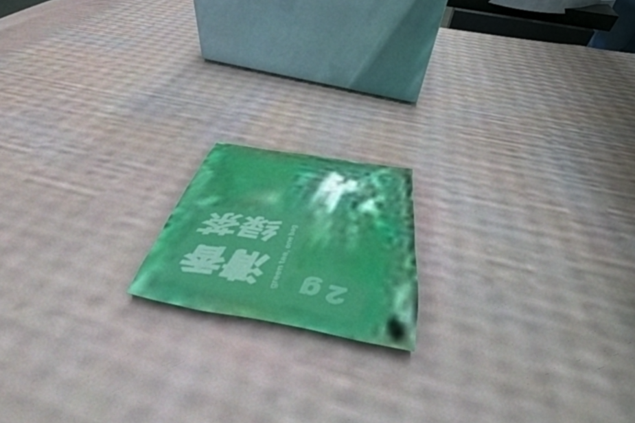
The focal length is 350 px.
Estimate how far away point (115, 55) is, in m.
0.265
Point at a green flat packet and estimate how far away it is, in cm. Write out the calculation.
Position in the image: (327, 229)
Endpoints: (171, 213), (415, 260)
Size in the image = √((415 - 171)² + (260 - 213)²) = 248 px
Real size ≈ 10.0 cm
Distance from the camera = focal length · real size / size in the image = 350 · 10.0 / 248 = 14.1 cm
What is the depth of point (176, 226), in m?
0.141
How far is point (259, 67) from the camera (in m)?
0.251
